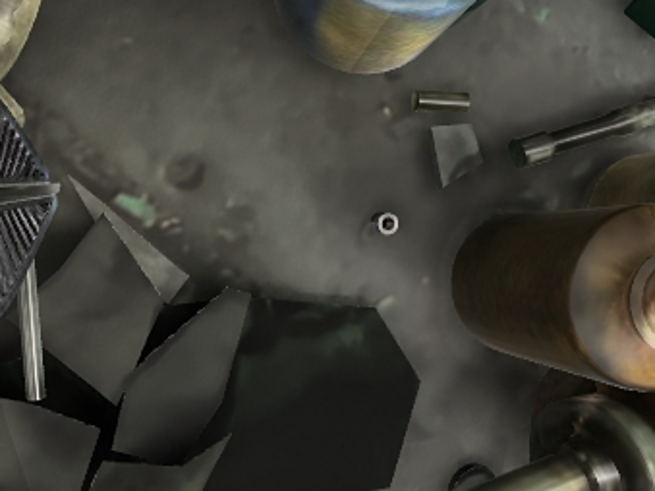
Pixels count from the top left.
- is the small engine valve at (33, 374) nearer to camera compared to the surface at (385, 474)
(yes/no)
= Yes.
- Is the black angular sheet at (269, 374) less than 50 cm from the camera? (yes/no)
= Yes.
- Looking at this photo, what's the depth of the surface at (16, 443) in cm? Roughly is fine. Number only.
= 24
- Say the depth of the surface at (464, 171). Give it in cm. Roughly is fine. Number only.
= 30
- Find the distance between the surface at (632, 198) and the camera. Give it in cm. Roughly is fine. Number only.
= 29
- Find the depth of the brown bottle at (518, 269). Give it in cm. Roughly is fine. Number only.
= 25
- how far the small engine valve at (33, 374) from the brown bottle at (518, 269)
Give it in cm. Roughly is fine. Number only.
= 15
